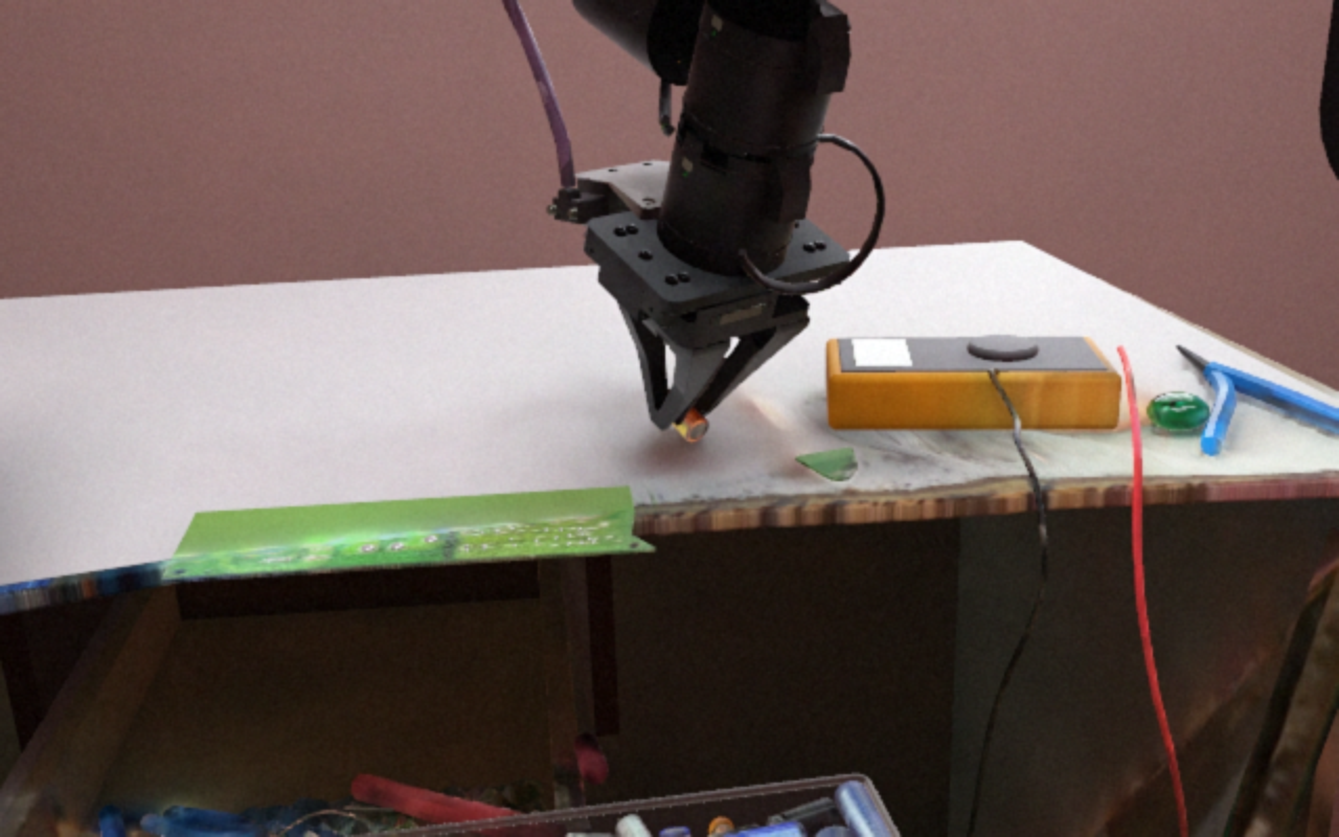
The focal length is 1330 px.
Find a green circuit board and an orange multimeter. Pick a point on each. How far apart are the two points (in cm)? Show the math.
Green circuit board: pixel (327, 526), depth ≈ 53.9 cm
Orange multimeter: pixel (1057, 386), depth ≈ 61.5 cm
Difference in the image plane ≈ 32.3 cm
Depth difference = 61.5 - 53.9 = 7.6 cm
Straight-line distance = √(difference in the image plane² + depth difference²) = √(32.3² + 7.6²) = 33.2 cm
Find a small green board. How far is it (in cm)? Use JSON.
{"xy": [840, 463], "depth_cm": 58.8}
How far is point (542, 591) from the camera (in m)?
0.826
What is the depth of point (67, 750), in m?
0.658
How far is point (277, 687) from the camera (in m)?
0.800
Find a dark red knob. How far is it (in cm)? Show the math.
Location: (588, 743)
Opposite edges: (580, 734), (600, 784)
Apparent size = √((600 - 580)² + (784 - 734)²) = 54 px
True size ≈ 2.6 cm
Depth = focal length · true size / apparent size = 1330 · 2.6 / 54 = 64.0 cm
